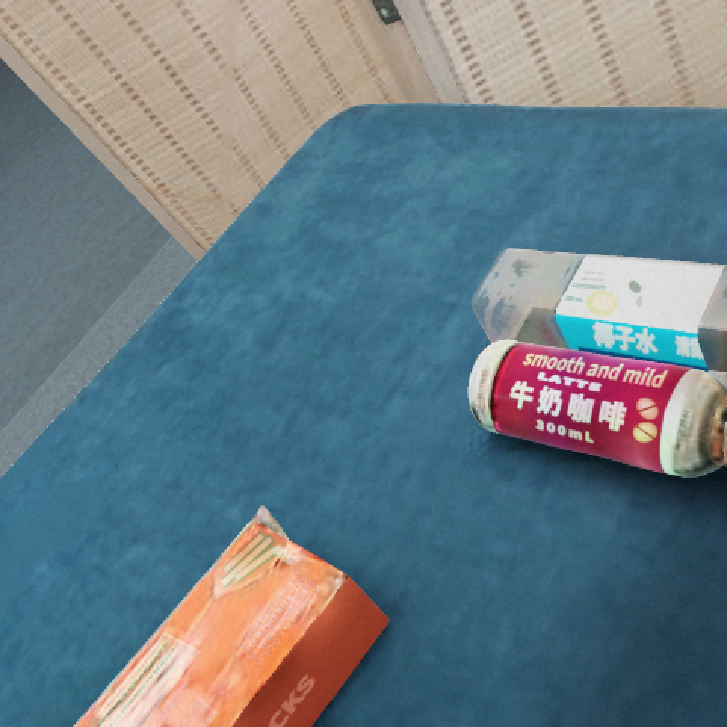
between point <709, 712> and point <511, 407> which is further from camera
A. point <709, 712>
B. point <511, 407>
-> B
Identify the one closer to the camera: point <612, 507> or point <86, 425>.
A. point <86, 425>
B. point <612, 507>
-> B
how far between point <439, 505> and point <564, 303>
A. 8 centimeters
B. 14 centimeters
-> B
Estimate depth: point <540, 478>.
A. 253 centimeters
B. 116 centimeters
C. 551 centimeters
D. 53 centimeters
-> D
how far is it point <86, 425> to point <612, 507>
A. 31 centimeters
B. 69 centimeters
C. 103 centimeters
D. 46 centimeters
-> D
